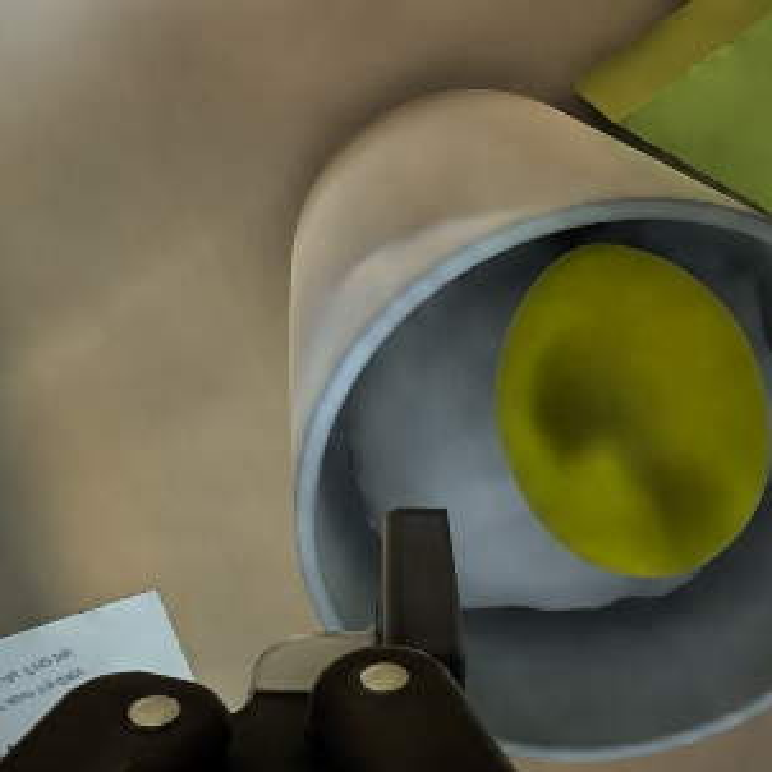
how much sideways and how much vertical for the gripper to target the spot at 458,44
Round it. Use a full sentence. Answer: The in-plane displacement between the gripper axis and the spot at 458,44 amounts to 1 cm left and 5 cm up.
What is the vertical displacement of the spot at 530,734 from the gripper axis in the end effector's frame? Round it. Use a full sentence. Answer: Aligning the fingers with the spot at 530,734, as seen in the wrist camera, takes a vertical move of 5 cm down.
From where the fingers are now, what move reaches the toy lemon? Give all three directions. Round it. Use a full sentence. Answer: My fingers reach the toy lemon once I move 0 cm left, 2 cm up and 3 cm forward.
would 2 cm of forward travel leave the gripper short of the spot at 530,734 Answer: yes
